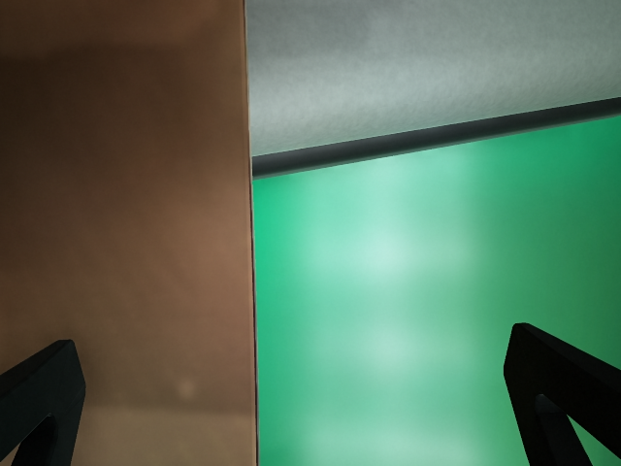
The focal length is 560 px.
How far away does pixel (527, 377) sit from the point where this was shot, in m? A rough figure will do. About 0.11 m.
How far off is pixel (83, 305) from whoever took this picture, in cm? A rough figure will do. About 13 cm from the camera.
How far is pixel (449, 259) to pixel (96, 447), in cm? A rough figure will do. approx 49 cm
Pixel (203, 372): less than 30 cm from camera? yes
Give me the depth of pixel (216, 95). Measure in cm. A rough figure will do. Close to 13 cm.
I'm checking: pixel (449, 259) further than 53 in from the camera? no
